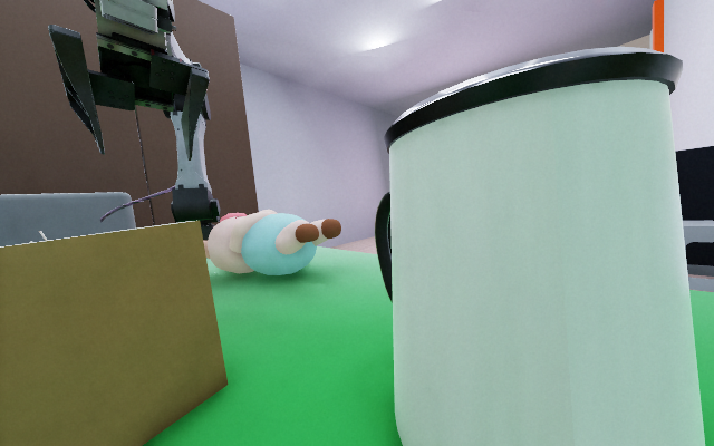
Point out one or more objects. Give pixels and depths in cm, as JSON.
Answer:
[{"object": "pink plush pig", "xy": [253, 233], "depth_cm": 30.8}, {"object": "white container", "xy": [543, 299], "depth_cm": 5.0}]

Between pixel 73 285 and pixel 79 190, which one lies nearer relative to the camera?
pixel 73 285

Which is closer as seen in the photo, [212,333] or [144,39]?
[212,333]

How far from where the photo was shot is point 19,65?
0.853 m

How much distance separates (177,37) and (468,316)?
5.717ft

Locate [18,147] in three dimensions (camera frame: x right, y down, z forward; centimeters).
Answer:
(-122.6, -27.3, 84.9)

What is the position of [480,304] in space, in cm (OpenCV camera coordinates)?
(2.9, 1.9, 5.6)

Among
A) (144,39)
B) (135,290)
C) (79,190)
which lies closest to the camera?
(135,290)

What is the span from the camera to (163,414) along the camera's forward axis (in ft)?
0.335

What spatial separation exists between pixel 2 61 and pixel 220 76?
2.396ft

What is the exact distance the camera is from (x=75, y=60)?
0.249 meters

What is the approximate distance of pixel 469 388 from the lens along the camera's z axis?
0.191 ft

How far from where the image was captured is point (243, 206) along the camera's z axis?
4.557 feet

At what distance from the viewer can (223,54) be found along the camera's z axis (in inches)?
52.15

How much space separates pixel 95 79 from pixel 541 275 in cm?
46.9

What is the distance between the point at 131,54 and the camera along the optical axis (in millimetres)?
281

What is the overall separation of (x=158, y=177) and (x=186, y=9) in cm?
89.1

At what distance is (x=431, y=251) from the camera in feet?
0.210
